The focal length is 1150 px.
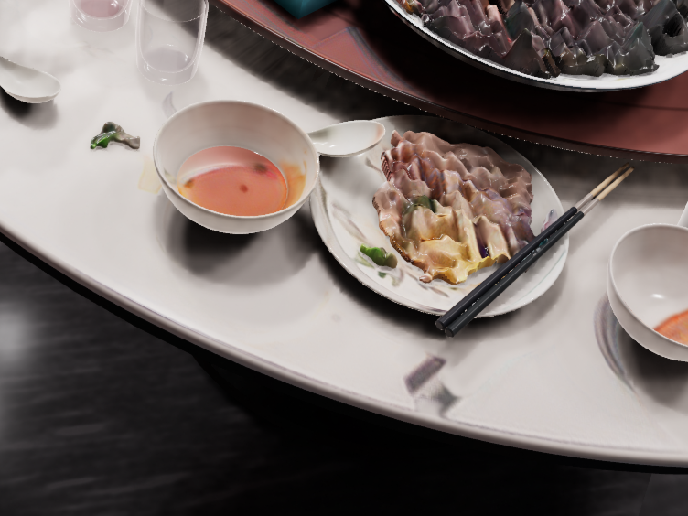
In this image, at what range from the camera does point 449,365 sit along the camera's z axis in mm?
826

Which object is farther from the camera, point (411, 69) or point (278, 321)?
point (411, 69)

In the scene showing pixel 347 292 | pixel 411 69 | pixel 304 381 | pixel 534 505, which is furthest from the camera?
pixel 534 505

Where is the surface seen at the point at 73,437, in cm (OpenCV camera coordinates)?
(-36.6, 24.4, 159.4)

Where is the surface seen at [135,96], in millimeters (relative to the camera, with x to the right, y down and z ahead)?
(-168, -131, 938)

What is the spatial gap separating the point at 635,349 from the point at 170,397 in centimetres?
93.0

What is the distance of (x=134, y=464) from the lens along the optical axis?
1586 millimetres

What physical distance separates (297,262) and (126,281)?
126mm

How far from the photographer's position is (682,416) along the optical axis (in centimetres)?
83.7

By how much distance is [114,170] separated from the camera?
2.897ft

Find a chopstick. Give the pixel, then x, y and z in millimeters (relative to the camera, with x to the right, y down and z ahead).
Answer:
(531, 245), at (144, -9, 881)

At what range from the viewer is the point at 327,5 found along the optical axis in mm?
987

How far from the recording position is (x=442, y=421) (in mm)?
795

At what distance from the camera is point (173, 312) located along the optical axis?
2.657ft

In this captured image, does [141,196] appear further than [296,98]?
No

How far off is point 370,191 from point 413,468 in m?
0.833

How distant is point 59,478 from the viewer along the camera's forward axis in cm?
155.3

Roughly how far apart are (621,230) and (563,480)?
832mm
